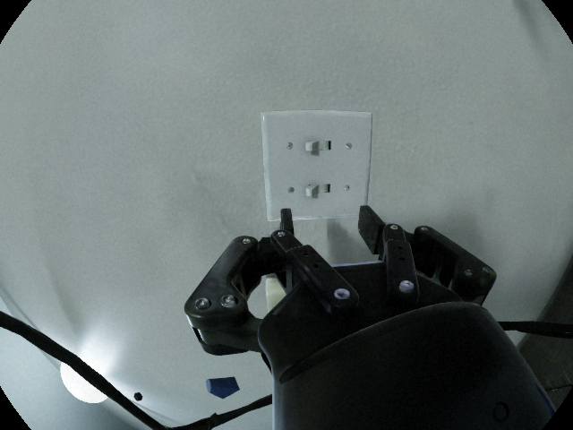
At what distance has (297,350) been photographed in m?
0.06

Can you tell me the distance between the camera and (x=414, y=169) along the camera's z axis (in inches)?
9.35

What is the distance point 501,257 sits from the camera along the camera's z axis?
0.31 metres

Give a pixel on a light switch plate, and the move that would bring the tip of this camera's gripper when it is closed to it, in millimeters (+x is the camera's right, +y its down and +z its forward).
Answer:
[282,187], offset (-33, -30, 64)

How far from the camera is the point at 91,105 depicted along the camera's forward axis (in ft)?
0.61

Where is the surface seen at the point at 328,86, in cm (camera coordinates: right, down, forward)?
(4.1, -12.7, 20.1)

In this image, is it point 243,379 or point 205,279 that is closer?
point 205,279

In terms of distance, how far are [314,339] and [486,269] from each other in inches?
3.45

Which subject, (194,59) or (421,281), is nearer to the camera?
(421,281)

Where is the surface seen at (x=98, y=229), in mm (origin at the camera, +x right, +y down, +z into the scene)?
(-272, 21, 255)

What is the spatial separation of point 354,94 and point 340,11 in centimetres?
9.6

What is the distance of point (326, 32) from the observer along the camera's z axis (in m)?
0.18

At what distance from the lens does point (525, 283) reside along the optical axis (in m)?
0.37

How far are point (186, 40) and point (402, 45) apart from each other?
8.98 inches

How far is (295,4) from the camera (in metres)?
0.16

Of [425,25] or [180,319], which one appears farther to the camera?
[180,319]

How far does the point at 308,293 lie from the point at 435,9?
1.088ft

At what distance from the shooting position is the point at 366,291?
0.08m
